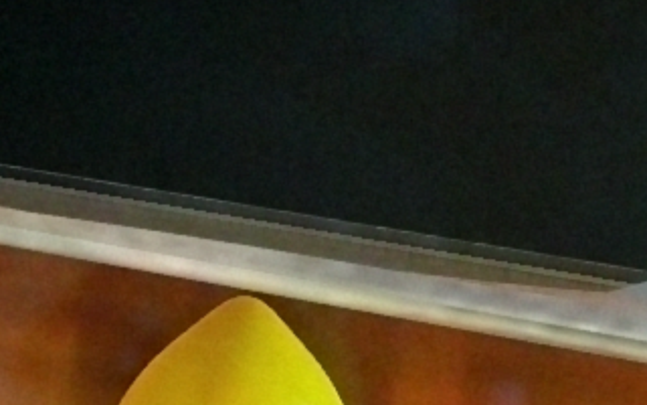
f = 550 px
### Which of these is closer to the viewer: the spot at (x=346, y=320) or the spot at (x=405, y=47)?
the spot at (x=405, y=47)

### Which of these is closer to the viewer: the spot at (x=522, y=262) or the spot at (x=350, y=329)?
the spot at (x=522, y=262)

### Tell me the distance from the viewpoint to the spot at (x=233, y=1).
2.3 in

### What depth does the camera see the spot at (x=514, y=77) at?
2.2 in

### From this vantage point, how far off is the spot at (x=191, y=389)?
2.7 in

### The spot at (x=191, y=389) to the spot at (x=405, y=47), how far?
1.9 in

